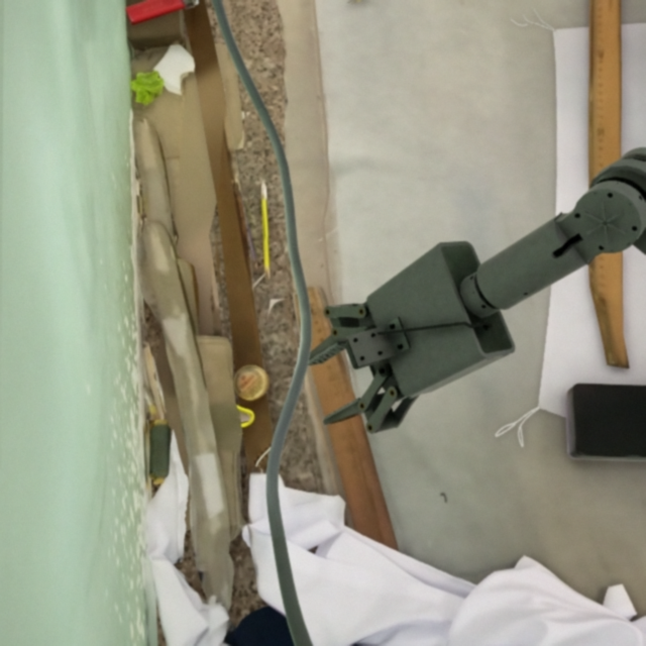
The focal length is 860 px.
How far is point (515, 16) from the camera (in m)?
1.032
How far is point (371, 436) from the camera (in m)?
0.887
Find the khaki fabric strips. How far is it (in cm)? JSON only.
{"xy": [199, 425], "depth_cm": 86.3}
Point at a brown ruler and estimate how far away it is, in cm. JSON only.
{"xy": [209, 64], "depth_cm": 101.1}
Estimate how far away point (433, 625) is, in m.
0.780
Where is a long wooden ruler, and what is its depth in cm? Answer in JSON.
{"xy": [610, 96], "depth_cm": 99.2}
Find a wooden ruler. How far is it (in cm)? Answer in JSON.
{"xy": [373, 522], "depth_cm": 86.1}
